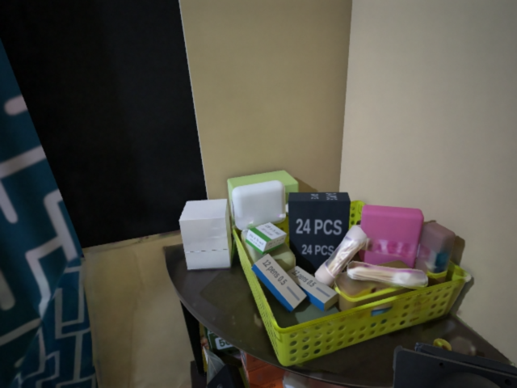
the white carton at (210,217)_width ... 8.9 cm.
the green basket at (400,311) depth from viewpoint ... 34.9 cm.
